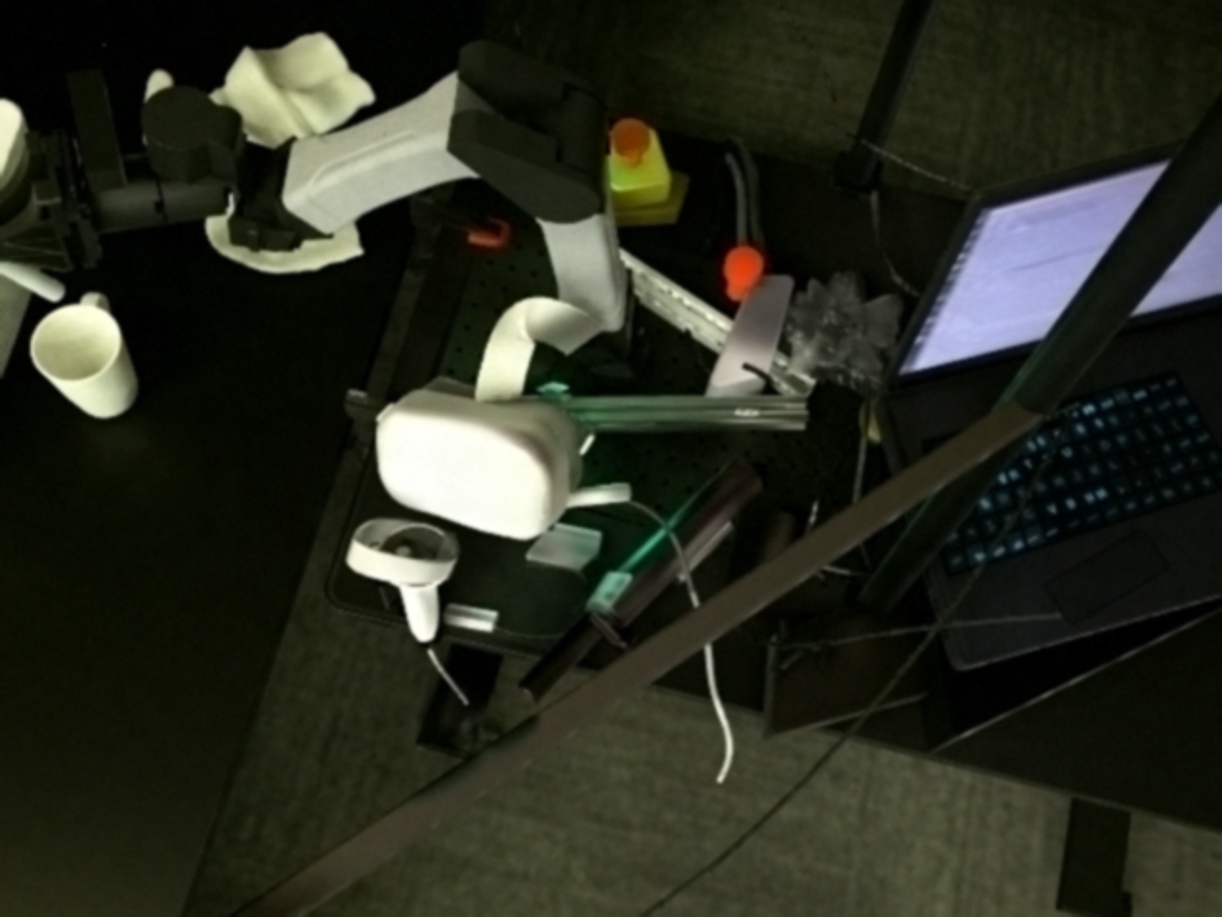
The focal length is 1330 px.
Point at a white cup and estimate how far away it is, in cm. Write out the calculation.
Location: (81, 365)
Opposite edges: (59, 308), (113, 416)
Size in the image = √((113 − 59)² + (416 − 308)²) = 121 px
True size ≈ 12.2 cm
Distance from the camera = focal length × true size ÷ size in the image = 1330 × 12.2 ÷ 121 = 134.1 cm
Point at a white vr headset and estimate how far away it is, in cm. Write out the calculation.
Location: (432, 434)
Opposite edges: (376, 444), (568, 411)
Size in the image = √((568 − 376)² + (444 − 411)²) = 195 px
True size ≈ 16.3 cm
Distance from the camera = focal length × true size ÷ size in the image = 1330 × 16.3 ÷ 195 = 111.2 cm
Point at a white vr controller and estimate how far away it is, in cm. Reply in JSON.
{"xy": [422, 553], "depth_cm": 113.1}
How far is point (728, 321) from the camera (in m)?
1.318
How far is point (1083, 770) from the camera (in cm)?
121.1
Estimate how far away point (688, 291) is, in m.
1.356
